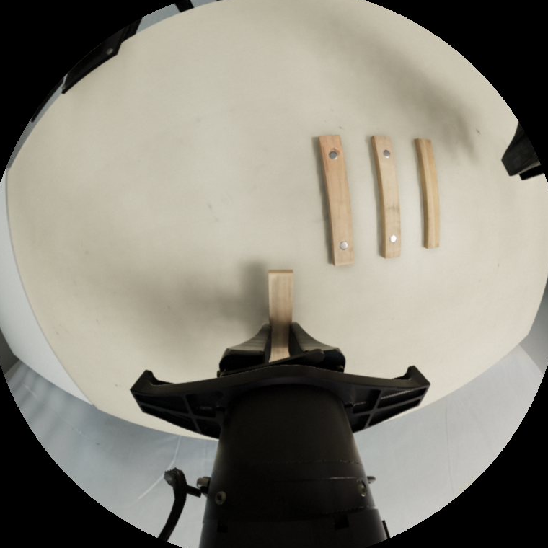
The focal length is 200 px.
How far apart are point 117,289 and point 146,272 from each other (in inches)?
2.25

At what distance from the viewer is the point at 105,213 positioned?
5.98 inches

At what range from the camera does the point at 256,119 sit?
0.418 ft

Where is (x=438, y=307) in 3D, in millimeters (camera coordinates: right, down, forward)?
(202, 41, 185)

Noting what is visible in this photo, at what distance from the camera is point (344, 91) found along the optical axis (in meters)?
0.114

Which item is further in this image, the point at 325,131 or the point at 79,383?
the point at 79,383

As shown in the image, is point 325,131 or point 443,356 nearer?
point 325,131

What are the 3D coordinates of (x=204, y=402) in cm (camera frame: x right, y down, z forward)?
(-3.4, 6.3, 7.9)

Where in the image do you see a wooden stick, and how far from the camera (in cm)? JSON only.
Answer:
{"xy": [345, 230], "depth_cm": 15.1}

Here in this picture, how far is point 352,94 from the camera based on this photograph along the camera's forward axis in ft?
0.376

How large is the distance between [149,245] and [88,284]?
0.133m

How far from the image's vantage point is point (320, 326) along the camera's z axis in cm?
19.1

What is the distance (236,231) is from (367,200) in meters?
0.115

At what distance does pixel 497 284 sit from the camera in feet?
0.568

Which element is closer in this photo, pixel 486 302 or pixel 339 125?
pixel 339 125

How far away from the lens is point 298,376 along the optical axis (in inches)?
2.69

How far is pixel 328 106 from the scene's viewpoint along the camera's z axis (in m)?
0.121

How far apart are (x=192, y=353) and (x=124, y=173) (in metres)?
0.211
